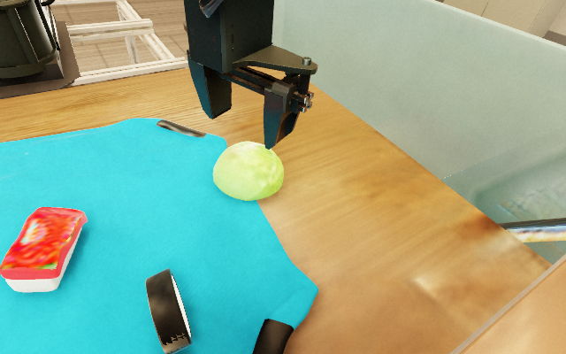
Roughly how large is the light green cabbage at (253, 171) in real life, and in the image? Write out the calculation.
Real size ~ 6.1 cm
Endpoints: (213, 171), (283, 171)
Apparent size = 283 - 213 = 70 px
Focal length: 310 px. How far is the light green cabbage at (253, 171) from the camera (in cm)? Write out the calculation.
Distance = focal length * real size / apparent size = 310 * 6.1 / 70 = 27.0 cm
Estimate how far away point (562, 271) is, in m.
0.086
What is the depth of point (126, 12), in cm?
64.2
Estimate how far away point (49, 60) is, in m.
0.379
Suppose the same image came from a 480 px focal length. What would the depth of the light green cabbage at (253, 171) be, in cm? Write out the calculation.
Distance = focal length * real size / apparent size = 480 * 6.1 / 70 = 41.8 cm
